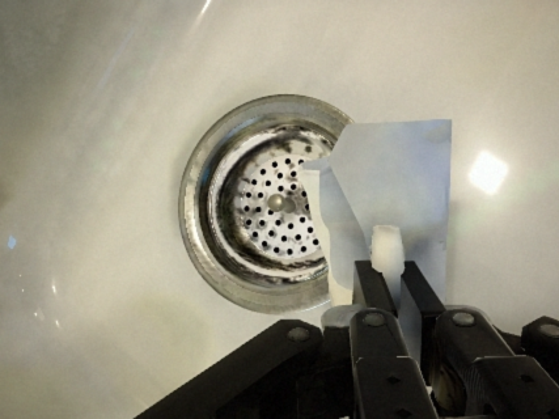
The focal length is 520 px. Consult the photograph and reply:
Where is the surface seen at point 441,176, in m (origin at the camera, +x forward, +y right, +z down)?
(0.154, 0.049, -0.010)

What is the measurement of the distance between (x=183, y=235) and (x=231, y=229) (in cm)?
2.7

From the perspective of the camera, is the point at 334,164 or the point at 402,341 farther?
the point at 334,164

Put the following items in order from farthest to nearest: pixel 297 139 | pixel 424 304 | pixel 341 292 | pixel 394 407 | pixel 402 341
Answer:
pixel 297 139 > pixel 341 292 > pixel 424 304 > pixel 402 341 > pixel 394 407

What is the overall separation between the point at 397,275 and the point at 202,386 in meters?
0.075

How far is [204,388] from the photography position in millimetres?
98

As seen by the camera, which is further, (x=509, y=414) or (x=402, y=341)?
(x=402, y=341)

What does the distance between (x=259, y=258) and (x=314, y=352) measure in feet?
0.574

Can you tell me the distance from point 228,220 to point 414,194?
15.6 centimetres

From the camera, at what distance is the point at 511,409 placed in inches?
3.35

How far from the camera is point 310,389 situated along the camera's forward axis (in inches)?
4.51

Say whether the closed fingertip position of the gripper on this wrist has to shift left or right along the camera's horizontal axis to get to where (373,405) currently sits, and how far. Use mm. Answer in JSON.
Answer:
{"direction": "left", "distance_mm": 18}

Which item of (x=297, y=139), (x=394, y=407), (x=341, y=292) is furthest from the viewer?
(x=297, y=139)

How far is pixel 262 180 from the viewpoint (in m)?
0.292

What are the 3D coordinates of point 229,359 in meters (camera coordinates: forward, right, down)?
(0.107, -0.010, 0.031)

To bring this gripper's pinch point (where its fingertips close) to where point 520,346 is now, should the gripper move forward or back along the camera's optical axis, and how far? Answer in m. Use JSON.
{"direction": "back", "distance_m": 0.049}

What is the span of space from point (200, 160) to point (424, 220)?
155 millimetres

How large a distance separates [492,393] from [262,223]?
206mm

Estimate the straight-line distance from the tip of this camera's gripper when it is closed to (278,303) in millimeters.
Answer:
101

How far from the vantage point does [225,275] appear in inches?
10.73

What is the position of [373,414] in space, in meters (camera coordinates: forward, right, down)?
(0.084, 0.015, 0.033)

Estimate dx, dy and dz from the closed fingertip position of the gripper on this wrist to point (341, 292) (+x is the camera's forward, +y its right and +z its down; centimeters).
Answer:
(5.1, -0.8, 0.9)

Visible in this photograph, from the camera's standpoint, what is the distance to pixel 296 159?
287mm

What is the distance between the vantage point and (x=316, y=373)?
114mm

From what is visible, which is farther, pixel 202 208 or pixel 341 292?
pixel 202 208

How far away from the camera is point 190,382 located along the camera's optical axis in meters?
0.100

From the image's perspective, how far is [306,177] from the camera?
170 millimetres
